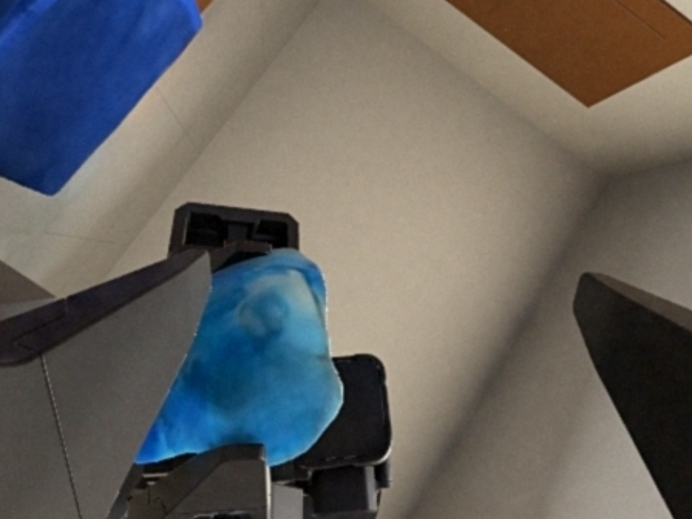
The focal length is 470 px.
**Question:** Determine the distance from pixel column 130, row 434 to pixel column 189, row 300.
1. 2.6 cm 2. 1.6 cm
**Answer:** 1

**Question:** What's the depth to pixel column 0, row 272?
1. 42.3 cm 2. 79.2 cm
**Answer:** 1

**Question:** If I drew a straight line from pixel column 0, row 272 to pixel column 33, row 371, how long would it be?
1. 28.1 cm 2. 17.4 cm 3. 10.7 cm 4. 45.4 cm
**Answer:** 4

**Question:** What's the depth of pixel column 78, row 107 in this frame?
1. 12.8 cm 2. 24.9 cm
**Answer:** 2

